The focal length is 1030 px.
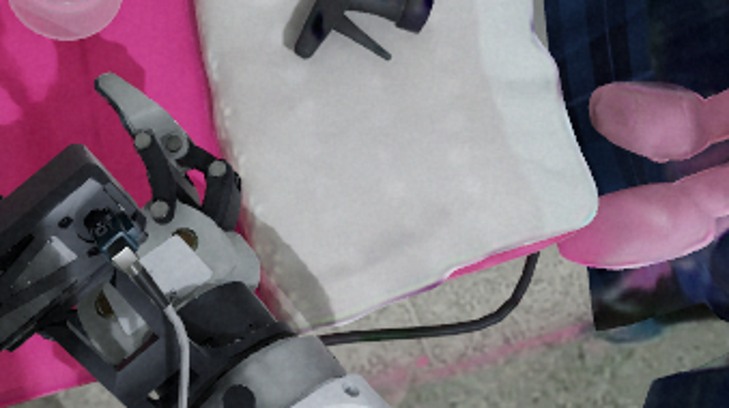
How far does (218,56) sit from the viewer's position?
1.950 ft

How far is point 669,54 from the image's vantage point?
796mm

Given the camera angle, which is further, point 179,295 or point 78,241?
point 179,295

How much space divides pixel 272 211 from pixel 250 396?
0.220 m

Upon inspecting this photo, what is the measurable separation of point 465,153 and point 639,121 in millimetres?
149

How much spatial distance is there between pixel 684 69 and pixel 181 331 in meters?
0.543

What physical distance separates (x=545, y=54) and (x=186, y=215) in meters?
0.307

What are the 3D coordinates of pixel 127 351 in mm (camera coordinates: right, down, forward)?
(-96, 60, 414)

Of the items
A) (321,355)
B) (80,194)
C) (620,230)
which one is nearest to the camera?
(80,194)

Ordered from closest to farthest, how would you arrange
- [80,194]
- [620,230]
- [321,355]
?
[80,194], [321,355], [620,230]

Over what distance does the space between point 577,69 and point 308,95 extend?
0.451 metres

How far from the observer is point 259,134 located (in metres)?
0.583

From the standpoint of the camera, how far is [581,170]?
2.128 ft

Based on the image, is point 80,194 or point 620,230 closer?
point 80,194

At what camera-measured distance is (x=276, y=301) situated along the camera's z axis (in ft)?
1.950

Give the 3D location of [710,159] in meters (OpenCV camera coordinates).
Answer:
(0.241, -0.031, 0.728)

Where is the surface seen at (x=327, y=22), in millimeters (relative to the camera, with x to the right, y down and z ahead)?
(-21, -102, 574)

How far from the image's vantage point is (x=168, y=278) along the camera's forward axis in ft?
1.381

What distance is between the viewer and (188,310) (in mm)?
406

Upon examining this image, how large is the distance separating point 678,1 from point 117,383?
0.585 m

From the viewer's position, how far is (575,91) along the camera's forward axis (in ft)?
3.225

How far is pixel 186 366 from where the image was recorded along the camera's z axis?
349 mm
